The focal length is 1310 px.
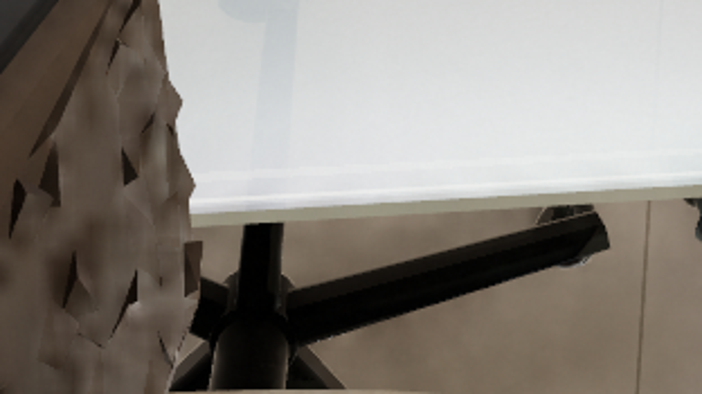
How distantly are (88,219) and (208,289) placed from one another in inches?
39.51

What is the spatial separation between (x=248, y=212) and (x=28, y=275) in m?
0.23

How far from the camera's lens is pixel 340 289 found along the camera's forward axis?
1.06 metres

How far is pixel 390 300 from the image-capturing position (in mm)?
1046

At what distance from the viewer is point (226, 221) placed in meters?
0.28

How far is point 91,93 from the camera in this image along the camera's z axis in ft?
0.21

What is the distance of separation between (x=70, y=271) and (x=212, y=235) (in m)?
1.09

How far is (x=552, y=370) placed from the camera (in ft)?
4.01

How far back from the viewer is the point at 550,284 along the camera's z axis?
1177mm

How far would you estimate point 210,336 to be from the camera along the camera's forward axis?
104.7cm

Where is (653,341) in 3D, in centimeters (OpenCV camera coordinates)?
(28.3, 13.5, 120.7)

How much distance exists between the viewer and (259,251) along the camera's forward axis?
102.0 cm

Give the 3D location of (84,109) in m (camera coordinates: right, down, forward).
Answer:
(-0.013, -0.004, 0.064)

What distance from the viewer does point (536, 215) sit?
44.94 inches

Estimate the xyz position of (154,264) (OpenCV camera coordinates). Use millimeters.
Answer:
(-11, 4, 74)
